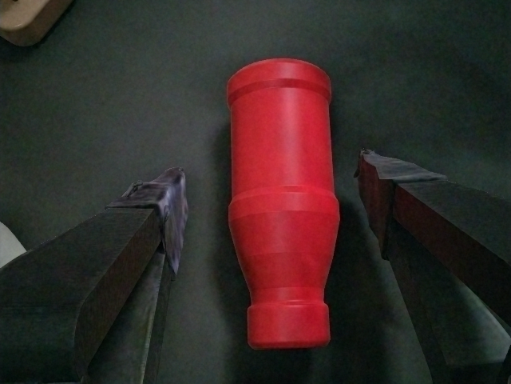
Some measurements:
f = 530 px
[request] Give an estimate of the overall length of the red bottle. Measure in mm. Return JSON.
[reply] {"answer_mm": 74}
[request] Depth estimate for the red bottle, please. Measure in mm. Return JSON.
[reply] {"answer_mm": 137}
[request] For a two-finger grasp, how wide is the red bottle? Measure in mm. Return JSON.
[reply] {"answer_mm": 29}
